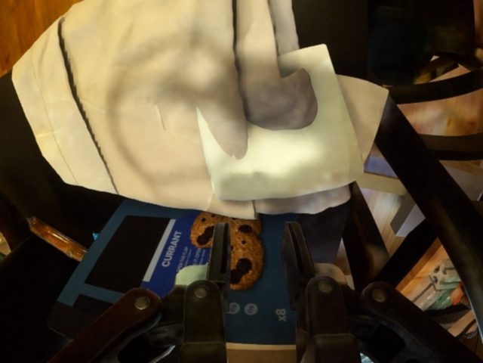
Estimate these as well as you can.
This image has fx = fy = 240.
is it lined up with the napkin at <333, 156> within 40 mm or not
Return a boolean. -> false
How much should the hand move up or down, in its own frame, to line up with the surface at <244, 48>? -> 90 mm up
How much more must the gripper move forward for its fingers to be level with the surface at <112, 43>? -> 84 mm
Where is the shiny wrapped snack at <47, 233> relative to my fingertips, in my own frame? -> 335 mm left, 138 mm down, 149 mm forward
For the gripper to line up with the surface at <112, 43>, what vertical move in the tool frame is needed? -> 106 mm up
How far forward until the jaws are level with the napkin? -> 64 mm
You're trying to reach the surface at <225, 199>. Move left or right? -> left
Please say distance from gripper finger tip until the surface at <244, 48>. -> 113 mm
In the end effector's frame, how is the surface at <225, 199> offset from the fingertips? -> 21 mm left, 29 mm down, 87 mm forward
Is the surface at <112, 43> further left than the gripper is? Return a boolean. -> true
